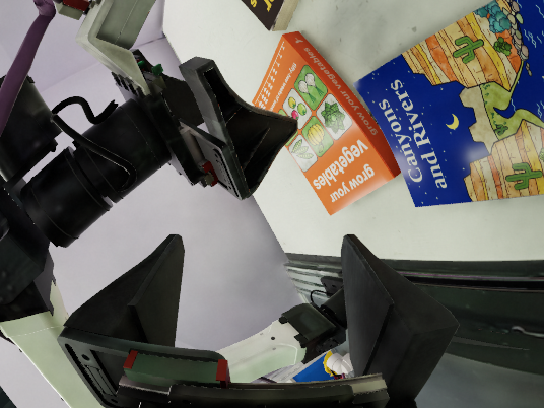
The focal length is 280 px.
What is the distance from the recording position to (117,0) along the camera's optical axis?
0.099m

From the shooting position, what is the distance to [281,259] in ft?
2.428

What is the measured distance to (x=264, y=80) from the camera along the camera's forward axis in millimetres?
344

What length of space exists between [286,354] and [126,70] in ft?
1.231

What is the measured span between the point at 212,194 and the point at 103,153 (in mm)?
556

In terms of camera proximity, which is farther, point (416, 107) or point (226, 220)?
point (226, 220)

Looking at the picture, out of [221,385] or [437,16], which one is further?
[437,16]

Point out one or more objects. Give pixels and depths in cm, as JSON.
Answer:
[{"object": "blue book", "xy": [457, 106], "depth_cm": 16.1}]

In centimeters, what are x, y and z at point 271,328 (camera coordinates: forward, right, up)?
(37.9, 0.0, -18.1)

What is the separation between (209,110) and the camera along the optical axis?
14.4 centimetres

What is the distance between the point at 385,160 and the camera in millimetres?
254

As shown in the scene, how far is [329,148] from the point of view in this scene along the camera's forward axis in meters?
0.312

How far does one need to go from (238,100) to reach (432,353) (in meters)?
0.156

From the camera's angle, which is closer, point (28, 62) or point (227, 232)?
point (28, 62)

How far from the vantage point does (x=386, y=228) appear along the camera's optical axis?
0.332 meters

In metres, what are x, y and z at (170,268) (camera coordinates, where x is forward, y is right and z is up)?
(0.125, -0.049, -0.031)

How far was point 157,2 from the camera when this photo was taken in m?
0.528

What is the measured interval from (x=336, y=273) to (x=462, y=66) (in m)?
0.425
